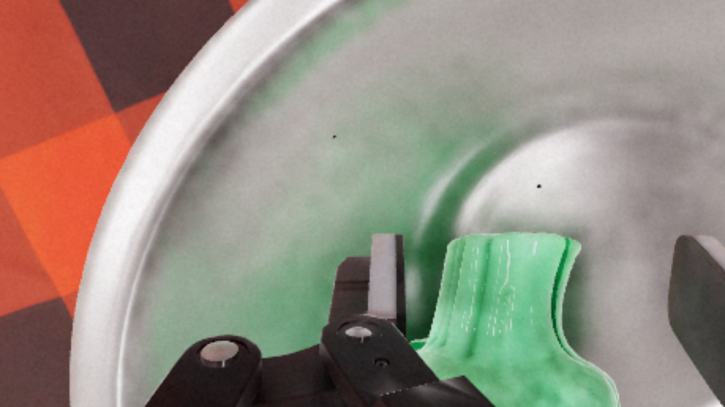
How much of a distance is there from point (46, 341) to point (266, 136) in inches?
5.21

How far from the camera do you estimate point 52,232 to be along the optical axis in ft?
0.69

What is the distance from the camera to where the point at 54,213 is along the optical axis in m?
0.21

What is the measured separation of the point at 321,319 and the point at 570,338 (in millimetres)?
63

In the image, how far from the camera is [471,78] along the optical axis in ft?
0.53

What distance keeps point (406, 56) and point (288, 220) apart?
4.3 centimetres

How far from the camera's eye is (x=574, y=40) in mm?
155

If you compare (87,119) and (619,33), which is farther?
(87,119)

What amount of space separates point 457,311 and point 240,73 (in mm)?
82

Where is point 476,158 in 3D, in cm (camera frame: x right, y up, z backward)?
(2.7, 1.1, -18.1)

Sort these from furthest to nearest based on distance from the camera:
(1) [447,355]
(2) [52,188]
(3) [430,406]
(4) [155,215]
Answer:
(2) [52,188] > (1) [447,355] > (4) [155,215] > (3) [430,406]

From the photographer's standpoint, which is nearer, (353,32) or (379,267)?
(353,32)

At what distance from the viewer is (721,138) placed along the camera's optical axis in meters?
0.17

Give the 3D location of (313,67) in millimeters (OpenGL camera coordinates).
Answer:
(-7, 20, -113)

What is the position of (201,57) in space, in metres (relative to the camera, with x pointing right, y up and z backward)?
(-0.023, 0.021, -0.108)

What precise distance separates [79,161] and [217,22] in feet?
0.18

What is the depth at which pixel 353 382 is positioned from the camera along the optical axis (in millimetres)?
106

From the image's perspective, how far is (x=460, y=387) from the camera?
98 millimetres

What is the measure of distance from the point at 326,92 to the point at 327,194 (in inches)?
1.51

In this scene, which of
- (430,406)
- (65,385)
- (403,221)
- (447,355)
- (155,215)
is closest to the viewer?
(430,406)

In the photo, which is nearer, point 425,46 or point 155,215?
point 155,215

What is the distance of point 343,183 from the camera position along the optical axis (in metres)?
0.17

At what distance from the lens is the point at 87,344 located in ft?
0.42
